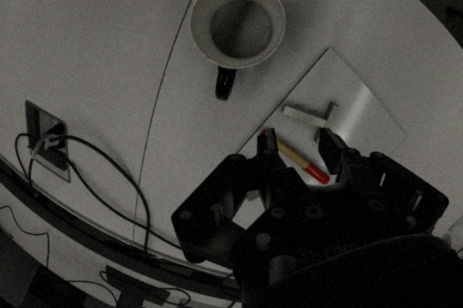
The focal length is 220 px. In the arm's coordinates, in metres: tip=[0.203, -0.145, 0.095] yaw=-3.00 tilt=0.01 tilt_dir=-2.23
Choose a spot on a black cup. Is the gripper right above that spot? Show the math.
Black cup: at (255, 18)
Where the gripper would land: (279, 99)
Offset right in the picture ≈ -0.030 m
Offset up in the picture ≈ 0.105 m
Picture right, in the arm's axes = (cos(yaw), sin(yaw)) = (cos(-3.00), sin(-3.00)) = (-0.990, -0.141)
Picture up, in the arm's axes = (-sin(yaw), cos(yaw)) = (0.141, -0.990)
Move = offset right × picture right + offset up × picture up = -0.030 × (-0.990, -0.141) + 0.105 × (0.141, -0.990) = (0.045, -0.100) m
Target = tip + move = (0.203, -0.145) + (0.045, -0.100) = (0.248, -0.245) m
Length of the move = √(0.045² + (-0.100)²) = 0.110 m
Lined up (within 0.02 m)? 0.110 ≥ 0.02, so no
